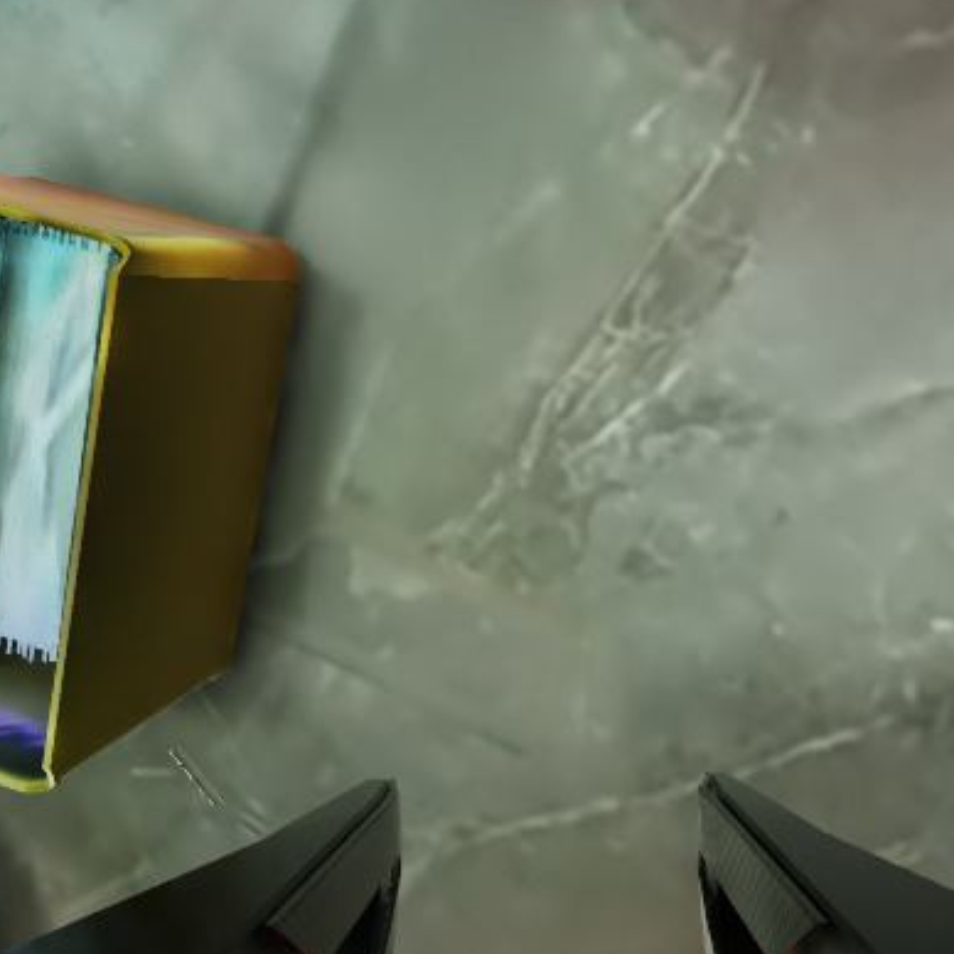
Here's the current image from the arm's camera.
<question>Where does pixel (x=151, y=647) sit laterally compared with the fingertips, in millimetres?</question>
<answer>Best guess: 86 millimetres left.</answer>
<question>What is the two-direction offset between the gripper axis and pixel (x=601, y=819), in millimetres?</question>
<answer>It's 11 millimetres right and 51 millimetres down in the gripper's frame.</answer>
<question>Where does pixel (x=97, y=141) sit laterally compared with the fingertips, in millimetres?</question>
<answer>Best guess: 109 millimetres left.</answer>
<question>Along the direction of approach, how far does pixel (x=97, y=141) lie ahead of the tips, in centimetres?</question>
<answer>Roughly 10.6 centimetres ahead of the tips.</answer>
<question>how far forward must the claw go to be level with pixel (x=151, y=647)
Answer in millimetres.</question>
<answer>Pixel (x=151, y=647) is 63 millimetres ahead.</answer>
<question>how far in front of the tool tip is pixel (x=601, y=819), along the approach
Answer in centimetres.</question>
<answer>I'd say 7.8 centimetres.</answer>
